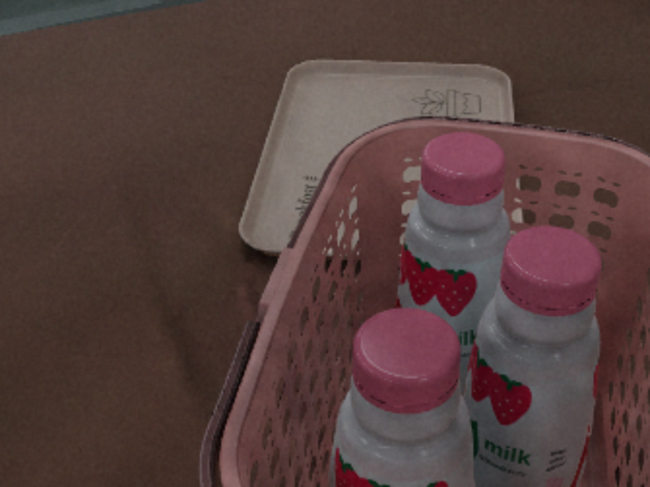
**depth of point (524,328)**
14 inches

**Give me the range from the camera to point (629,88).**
34 inches

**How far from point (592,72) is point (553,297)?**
24 inches

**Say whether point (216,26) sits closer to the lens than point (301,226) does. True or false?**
false

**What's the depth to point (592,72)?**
35 inches

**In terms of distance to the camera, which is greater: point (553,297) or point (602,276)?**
point (602,276)

